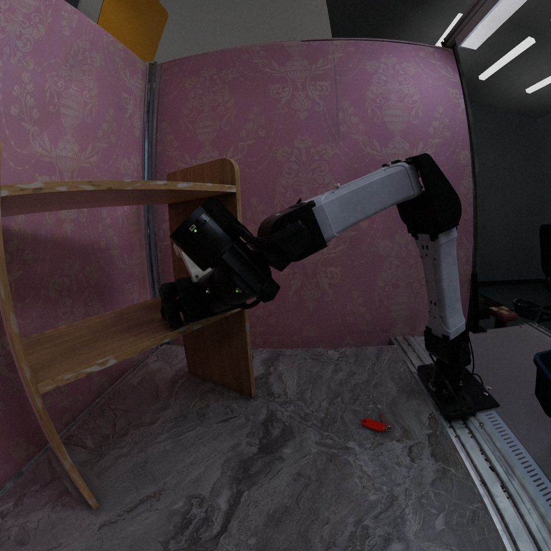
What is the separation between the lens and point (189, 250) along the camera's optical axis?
31.5 centimetres

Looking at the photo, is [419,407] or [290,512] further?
[419,407]

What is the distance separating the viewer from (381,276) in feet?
2.611

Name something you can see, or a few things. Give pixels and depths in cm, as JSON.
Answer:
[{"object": "red key tag", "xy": [383, 425], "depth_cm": 43.5}, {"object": "red block", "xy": [501, 312], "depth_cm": 82.4}, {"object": "wooden shelf", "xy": [123, 333], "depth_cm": 38.2}]

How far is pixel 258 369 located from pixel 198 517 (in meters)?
0.429

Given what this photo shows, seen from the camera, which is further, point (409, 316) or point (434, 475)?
point (409, 316)

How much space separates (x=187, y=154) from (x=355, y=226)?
537 mm

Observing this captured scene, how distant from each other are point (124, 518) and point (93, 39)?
0.968m

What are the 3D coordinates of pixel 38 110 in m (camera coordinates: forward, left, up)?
(0.361, 0.460, 0.319)

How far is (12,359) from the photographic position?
0.338 meters

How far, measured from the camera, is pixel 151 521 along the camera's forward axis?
0.256 metres

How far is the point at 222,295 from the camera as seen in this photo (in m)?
0.348

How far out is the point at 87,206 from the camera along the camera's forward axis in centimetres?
41.4

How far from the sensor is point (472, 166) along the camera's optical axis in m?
0.713

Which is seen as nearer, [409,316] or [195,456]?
[195,456]

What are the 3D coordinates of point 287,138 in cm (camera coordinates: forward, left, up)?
(75.2, -3.4, 38.6)

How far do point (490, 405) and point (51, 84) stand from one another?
43.10 inches

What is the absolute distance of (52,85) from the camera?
376 millimetres
